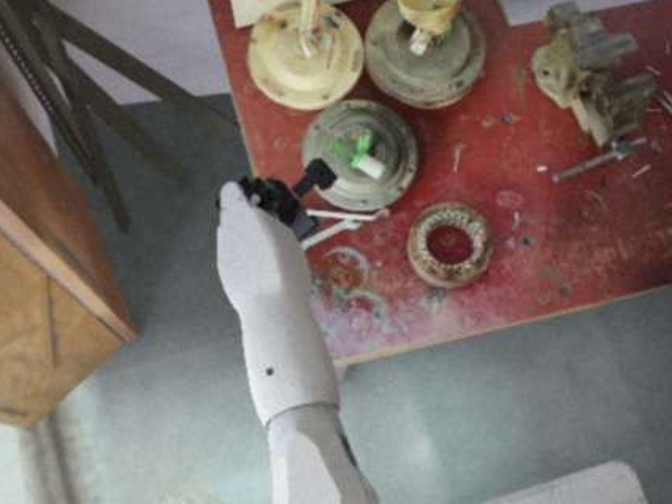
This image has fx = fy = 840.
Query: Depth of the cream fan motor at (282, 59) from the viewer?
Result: Its depth is about 1.48 m.
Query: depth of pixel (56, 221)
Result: 1.62 m from the camera.
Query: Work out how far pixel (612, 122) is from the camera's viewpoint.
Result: About 1.44 m.
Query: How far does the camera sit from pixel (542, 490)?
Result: 1.91 m, roughly.
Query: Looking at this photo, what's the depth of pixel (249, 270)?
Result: Maybe 1.06 m.
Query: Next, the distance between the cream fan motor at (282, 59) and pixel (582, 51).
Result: Around 0.51 m, point to point.
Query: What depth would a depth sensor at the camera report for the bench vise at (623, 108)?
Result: It's 1.42 m away.
